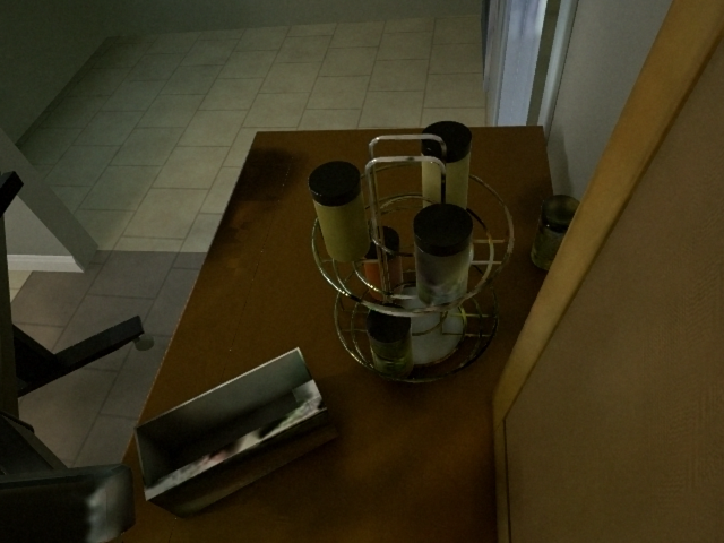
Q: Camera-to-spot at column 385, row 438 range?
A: Estimated at 19.5 inches.
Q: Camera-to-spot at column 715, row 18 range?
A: Estimated at 6.5 inches.
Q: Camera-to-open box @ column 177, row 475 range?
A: Estimated at 16.5 inches.
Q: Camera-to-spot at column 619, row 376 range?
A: Estimated at 8.7 inches.
